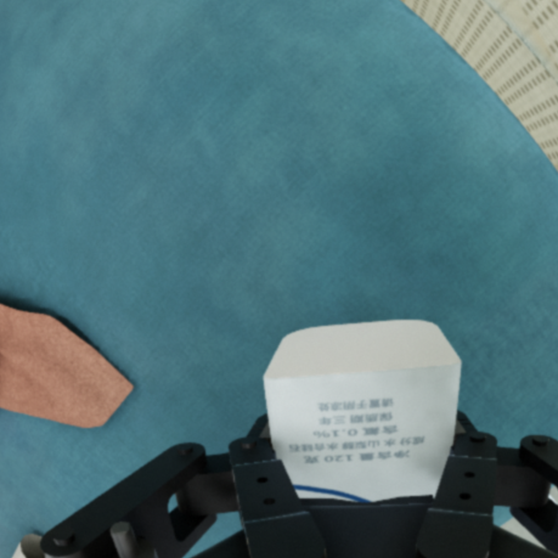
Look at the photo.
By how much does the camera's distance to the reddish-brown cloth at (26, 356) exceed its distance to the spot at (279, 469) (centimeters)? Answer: About 18.1 centimeters.
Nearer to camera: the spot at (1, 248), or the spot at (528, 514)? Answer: The spot at (528, 514).
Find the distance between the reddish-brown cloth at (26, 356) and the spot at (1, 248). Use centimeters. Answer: About 8.7 centimeters.
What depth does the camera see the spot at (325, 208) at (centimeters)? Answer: About 22.1 centimeters.
